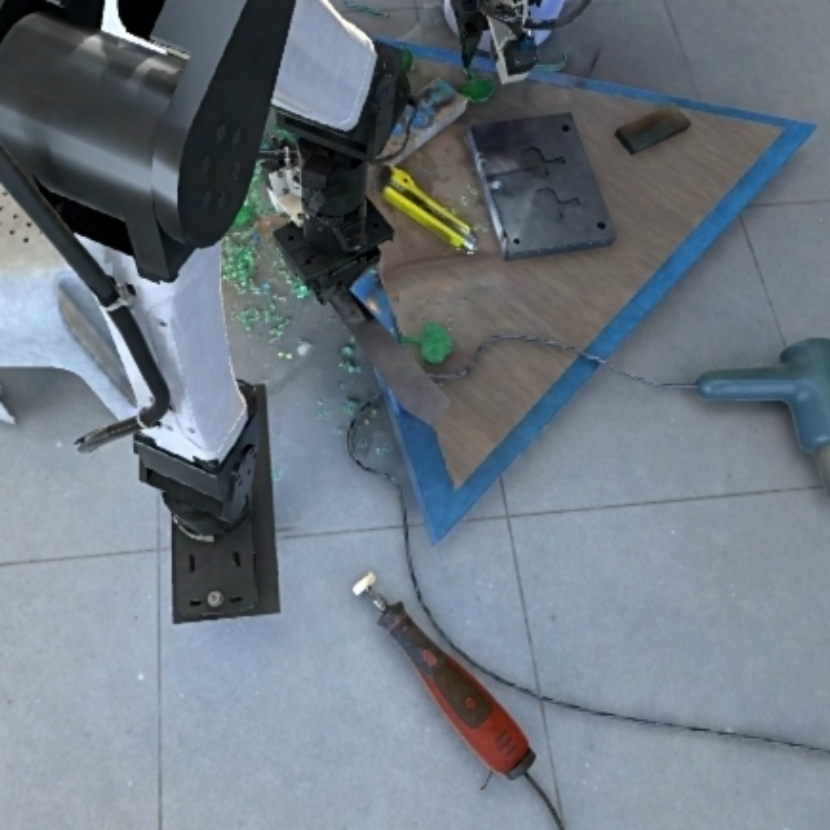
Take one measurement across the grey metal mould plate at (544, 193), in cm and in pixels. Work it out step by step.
Actual size ≈ 14.5 cm
Edge pixels: (486, 201), (591, 169)
Size in pixels = √((591 - 486)² + (201 - 169)²) = 110 px
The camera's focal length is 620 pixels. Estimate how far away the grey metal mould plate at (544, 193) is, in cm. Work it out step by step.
Distance = focal length × actual size / size in pixels = 620 × 14.5 / 110 = 81.7 cm
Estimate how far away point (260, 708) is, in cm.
64.6
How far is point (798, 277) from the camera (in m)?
0.83
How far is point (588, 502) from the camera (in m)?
0.72
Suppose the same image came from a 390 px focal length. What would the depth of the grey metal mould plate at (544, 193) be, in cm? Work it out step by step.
Distance = focal length × actual size / size in pixels = 390 × 14.5 / 110 = 51.4 cm
